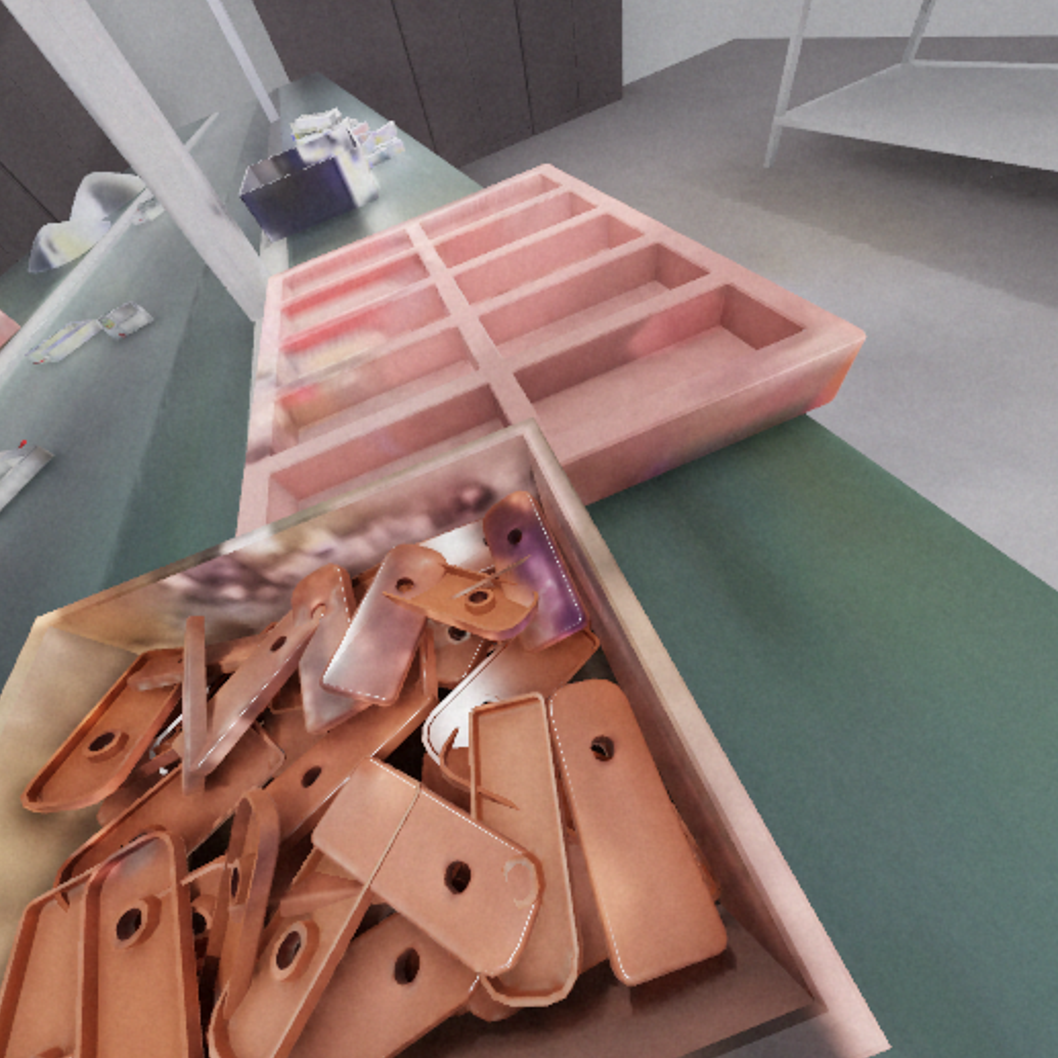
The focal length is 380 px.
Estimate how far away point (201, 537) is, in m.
0.273
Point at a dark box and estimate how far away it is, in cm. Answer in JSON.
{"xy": [328, 185], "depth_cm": 57.9}
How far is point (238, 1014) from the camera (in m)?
0.087
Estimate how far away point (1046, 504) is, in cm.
89.9
